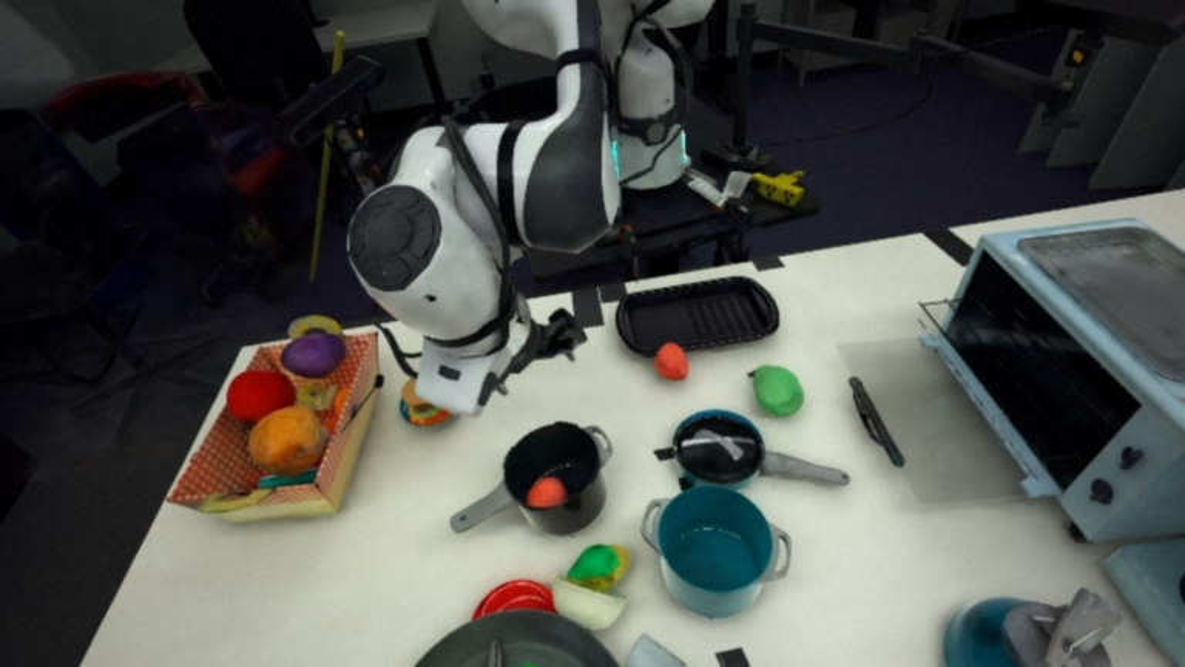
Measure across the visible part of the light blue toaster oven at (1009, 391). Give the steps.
Actual size ≈ 30.8 cm
Edges: (1009, 231), (1009, 498)
Size in pixels = 498 - 231 = 267 px
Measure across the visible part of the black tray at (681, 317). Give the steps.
Actual size ≈ 25.8 cm
Edges: (617, 329), (775, 303)
Size in pixels = √((775 - 617)² + (329 - 303)²) = 160 px
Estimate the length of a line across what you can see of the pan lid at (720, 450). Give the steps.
Actual size ≈ 11.3 cm
Edges: (672, 450), (764, 450)
Size in pixels = 764 - 672 = 92 px
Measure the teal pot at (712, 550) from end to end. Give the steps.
Actual size ≈ 12.3 cm
Edges: (666, 581), (756, 506)
Size in pixels = √((756 - 666)² + (581 - 506)²) = 117 px
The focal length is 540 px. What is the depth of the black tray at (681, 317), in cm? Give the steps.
Distance from the camera = focal length · actual size / size in pixels = 540 · 25.8 / 160 = 87.1 cm
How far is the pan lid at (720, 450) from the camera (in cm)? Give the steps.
Distance from the camera = focal length · actual size / size in pixels = 540 · 11.3 / 92 = 66.3 cm
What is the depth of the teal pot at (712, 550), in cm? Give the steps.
Distance from the camera = focal length · actual size / size in pixels = 540 · 12.3 / 117 = 56.8 cm
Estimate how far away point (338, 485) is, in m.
0.70
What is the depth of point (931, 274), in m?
0.92
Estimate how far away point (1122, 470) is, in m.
0.50
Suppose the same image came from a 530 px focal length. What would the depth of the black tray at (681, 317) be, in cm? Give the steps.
Distance from the camera = focal length · actual size / size in pixels = 530 · 25.8 / 160 = 85.5 cm
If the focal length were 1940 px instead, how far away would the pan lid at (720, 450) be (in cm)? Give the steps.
Distance from the camera = focal length · actual size / size in pixels = 1940 · 11.3 / 92 = 238.3 cm
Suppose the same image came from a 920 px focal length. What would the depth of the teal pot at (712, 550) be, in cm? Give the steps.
Distance from the camera = focal length · actual size / size in pixels = 920 · 12.3 / 117 = 96.7 cm
